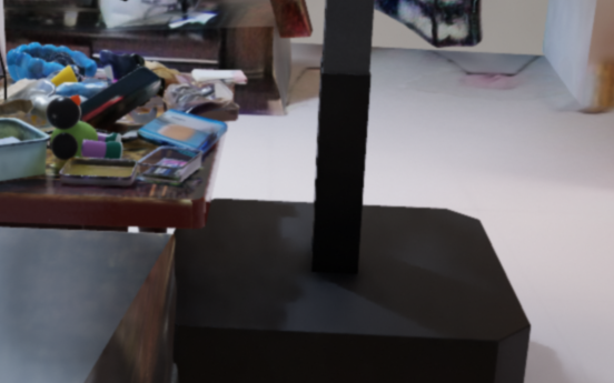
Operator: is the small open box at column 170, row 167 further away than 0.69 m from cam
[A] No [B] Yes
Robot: [B]
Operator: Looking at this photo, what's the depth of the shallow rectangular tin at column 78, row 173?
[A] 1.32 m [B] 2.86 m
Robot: [A]
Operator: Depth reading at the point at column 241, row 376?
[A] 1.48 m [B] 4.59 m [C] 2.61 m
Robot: [A]
